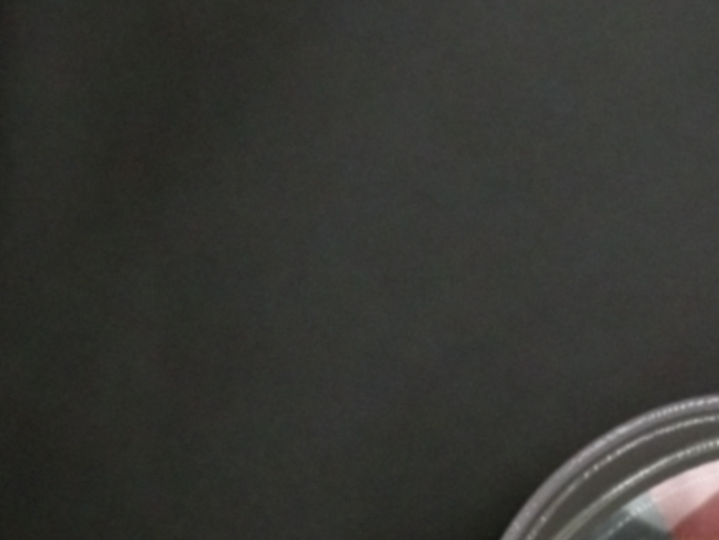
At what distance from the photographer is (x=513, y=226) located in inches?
6.03

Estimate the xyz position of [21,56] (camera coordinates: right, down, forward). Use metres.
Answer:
(-0.037, -0.024, 0.151)

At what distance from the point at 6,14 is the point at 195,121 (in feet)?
0.078

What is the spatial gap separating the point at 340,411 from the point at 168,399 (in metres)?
0.020

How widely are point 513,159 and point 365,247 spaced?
19 mm

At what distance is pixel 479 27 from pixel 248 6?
0.025 metres

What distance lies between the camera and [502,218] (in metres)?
0.153

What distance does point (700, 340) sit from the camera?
0.155 m

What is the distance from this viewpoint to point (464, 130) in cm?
15.2

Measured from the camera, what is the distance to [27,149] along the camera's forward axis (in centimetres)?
15.3

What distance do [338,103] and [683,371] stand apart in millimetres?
49

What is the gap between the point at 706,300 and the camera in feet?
0.505

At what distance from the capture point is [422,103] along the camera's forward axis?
0.497ft

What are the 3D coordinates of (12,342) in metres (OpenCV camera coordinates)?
(-0.039, 0.008, 0.156)

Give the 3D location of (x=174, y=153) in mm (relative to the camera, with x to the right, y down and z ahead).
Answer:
(-21, -13, 152)

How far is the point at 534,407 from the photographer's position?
0.156 m

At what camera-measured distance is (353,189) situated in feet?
0.501

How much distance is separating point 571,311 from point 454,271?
14 millimetres
